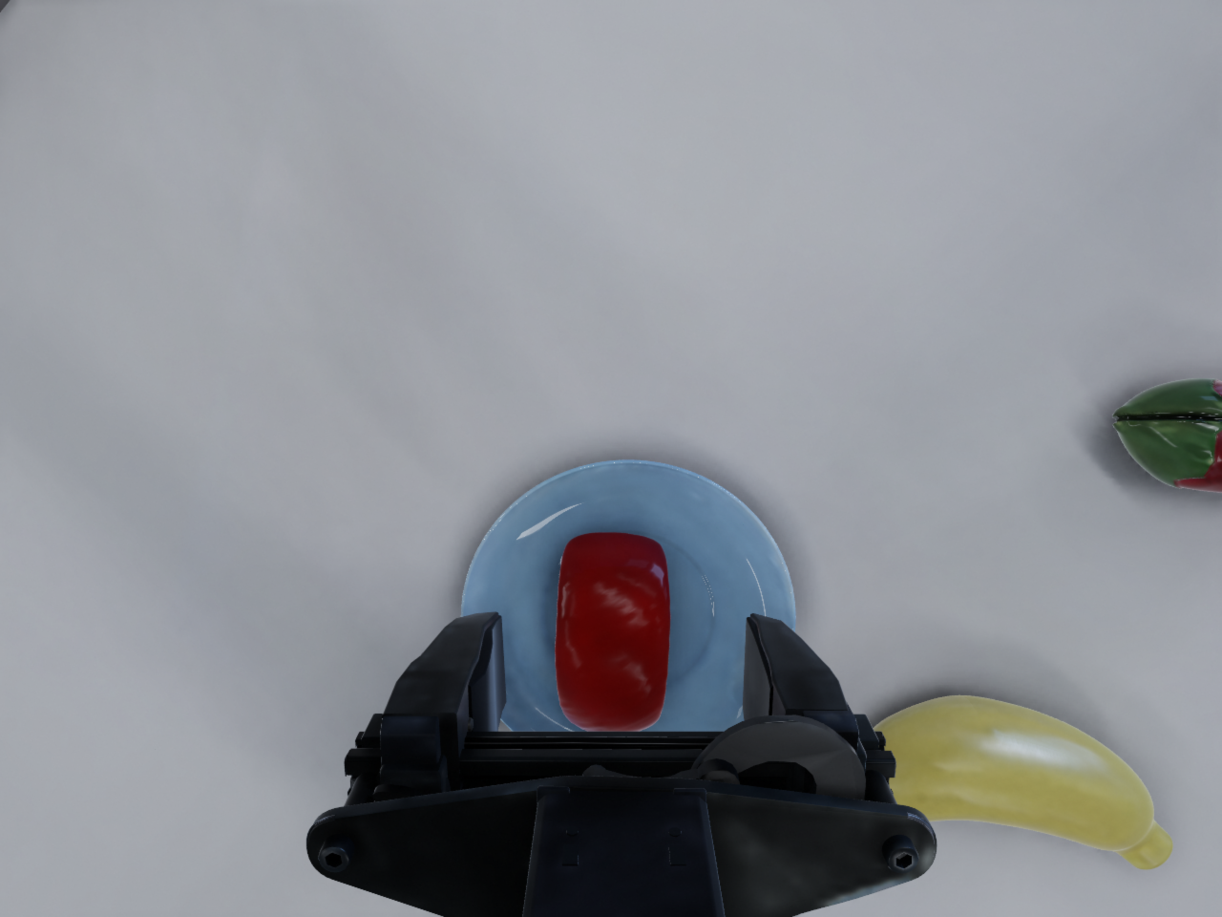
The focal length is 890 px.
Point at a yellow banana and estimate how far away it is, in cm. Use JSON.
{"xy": [1002, 754], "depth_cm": 23.5}
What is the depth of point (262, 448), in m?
0.25
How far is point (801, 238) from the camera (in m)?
0.24
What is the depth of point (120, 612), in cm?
26.1
